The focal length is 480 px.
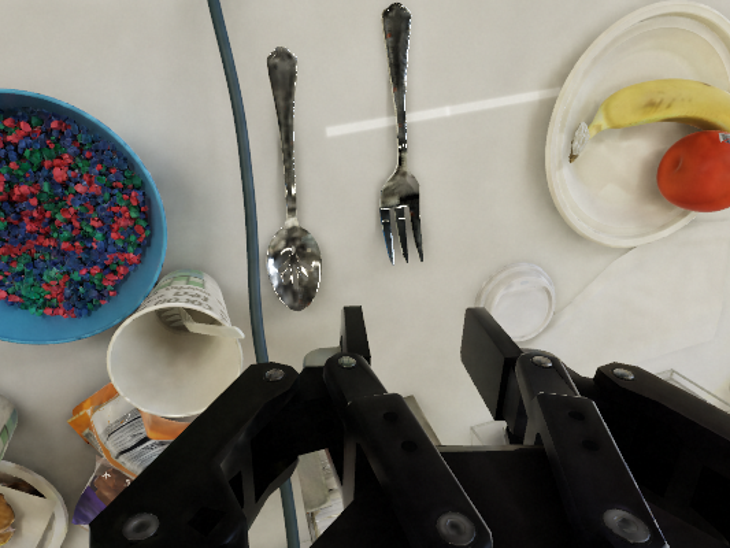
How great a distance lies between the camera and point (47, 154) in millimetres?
318

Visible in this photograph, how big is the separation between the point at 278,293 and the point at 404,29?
0.805ft

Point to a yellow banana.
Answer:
(664, 107)

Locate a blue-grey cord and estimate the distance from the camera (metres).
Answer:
(263, 358), 0.315 metres

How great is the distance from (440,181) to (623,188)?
0.203 meters

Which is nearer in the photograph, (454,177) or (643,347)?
(454,177)

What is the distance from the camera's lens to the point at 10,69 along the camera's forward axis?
1.083 ft

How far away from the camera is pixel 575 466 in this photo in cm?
8.4

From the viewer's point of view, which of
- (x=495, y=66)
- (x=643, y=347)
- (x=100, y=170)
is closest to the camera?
(x=100, y=170)

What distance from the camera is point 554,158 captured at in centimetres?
44.7

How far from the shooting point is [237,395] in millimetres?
106

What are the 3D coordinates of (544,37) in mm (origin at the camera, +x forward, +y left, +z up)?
(429, -158, 209)

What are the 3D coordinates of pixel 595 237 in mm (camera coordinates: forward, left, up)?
(489, -230, 37)

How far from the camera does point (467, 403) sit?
1.805 ft

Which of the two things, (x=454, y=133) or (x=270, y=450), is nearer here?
(x=270, y=450)

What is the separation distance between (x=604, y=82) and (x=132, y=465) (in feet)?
1.783

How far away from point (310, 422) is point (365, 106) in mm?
342

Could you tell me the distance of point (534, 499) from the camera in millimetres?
85

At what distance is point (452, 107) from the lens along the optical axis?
428 mm
